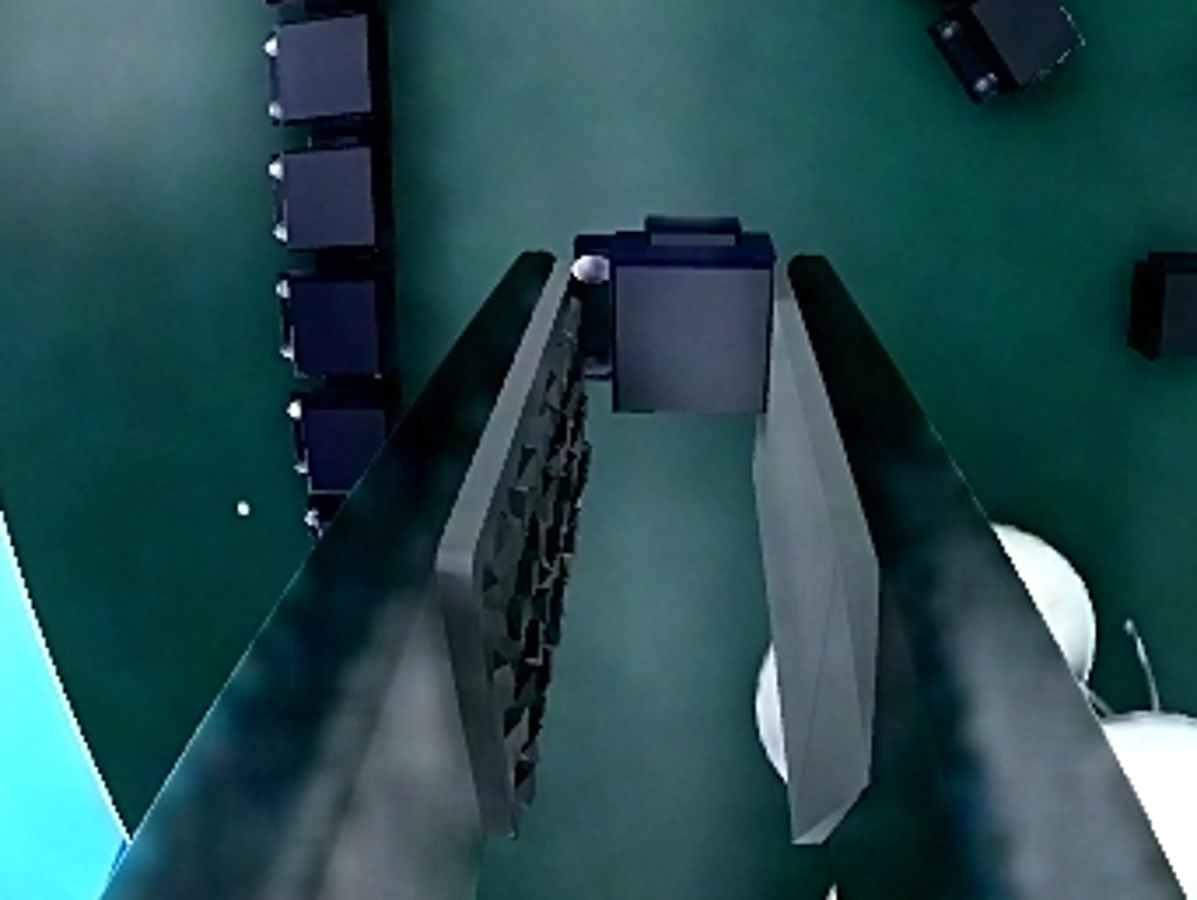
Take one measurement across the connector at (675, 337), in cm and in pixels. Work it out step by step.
Actual span ≈ 1.8 cm
Edges: (675, 217), (675, 413)
Span in pixels = 413 - 217 = 196 px
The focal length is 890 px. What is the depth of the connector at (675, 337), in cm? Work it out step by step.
Depth = focal length · actual span / span in pixels = 890 · 1.8 / 196 = 8.2 cm
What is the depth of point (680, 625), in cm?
15.5
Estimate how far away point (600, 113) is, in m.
0.130
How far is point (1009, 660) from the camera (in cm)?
3.5
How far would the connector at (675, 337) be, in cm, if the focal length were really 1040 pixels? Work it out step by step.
Depth = focal length · actual span / span in pixels = 1040 · 1.8 / 196 = 9.6 cm
